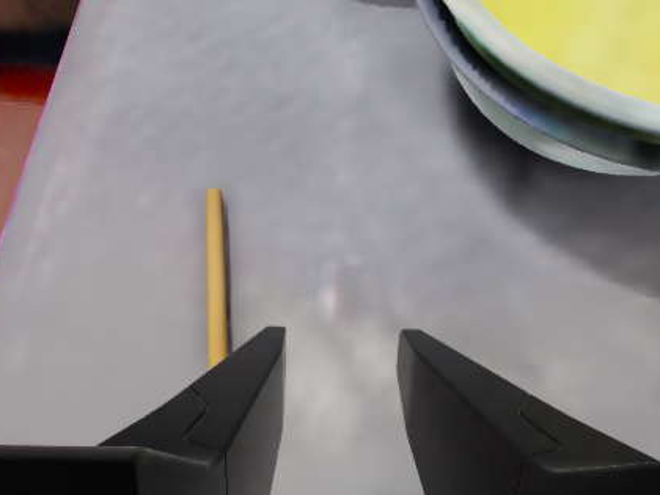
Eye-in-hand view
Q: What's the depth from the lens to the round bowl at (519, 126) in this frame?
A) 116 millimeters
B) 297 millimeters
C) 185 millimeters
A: C
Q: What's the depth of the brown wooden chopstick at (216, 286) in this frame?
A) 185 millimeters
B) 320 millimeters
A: A
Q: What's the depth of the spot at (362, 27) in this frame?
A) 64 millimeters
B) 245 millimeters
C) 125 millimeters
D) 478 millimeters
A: B
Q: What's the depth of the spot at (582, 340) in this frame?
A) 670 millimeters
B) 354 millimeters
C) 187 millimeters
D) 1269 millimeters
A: C
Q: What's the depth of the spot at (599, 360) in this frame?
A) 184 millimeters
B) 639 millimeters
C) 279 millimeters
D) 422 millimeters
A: A
